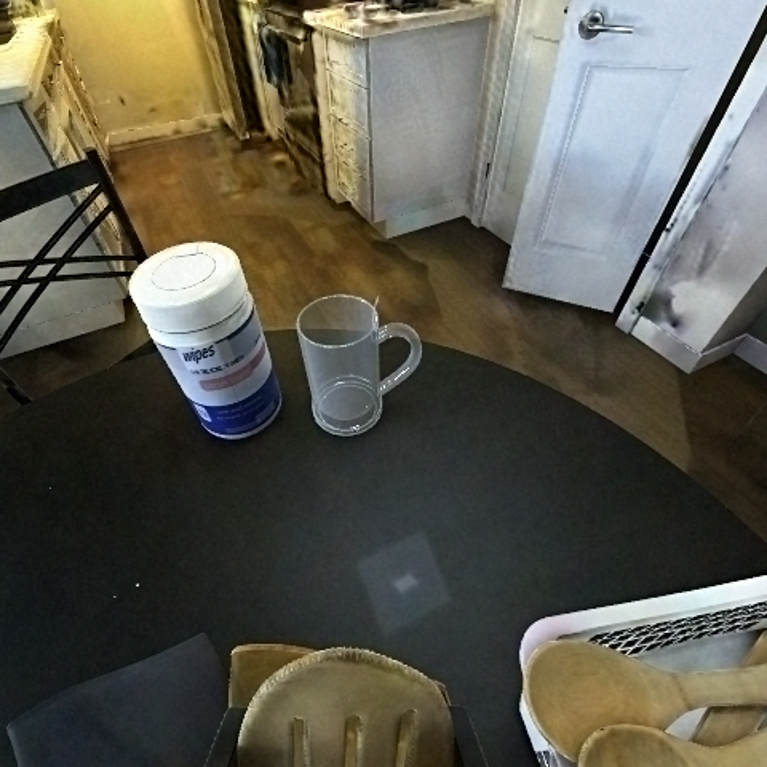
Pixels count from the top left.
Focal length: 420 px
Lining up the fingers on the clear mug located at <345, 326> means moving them 4 mm left and 191 mm up.
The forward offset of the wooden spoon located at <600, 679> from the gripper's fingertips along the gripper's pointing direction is 127 mm.
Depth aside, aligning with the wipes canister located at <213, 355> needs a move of 135 mm left and 148 mm up.
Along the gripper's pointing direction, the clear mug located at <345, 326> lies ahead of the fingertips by 356 mm.
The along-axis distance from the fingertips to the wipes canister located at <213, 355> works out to 279 mm.
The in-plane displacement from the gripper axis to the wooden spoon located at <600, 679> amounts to 151 mm right and 67 mm down.
